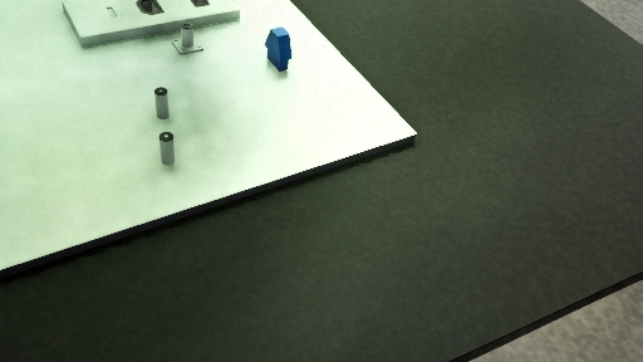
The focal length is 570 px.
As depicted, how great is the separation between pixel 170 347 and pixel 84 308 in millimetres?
45

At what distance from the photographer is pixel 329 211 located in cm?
32.2

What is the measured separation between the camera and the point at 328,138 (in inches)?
13.97

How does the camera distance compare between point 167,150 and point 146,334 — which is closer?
point 146,334

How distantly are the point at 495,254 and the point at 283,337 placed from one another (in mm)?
130

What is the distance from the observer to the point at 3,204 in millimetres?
288

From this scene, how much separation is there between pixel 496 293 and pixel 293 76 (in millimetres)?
198

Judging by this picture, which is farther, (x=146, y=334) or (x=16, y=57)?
(x=16, y=57)

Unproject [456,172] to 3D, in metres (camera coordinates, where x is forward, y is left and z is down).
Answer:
(0.359, -0.085, -0.005)

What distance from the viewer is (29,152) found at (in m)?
0.314

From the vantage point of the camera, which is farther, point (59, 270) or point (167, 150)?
point (167, 150)

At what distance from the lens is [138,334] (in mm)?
256

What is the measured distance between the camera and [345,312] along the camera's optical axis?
279 mm

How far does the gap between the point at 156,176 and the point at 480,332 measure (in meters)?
0.189

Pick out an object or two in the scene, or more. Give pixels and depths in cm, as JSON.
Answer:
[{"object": "small blue block", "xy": [278, 55], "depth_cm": 38.7}]

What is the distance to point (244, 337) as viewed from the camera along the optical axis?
10.33 inches

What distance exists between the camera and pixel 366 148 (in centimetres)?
35.3

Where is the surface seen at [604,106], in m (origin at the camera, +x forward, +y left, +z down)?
(0.432, -0.215, -0.057)
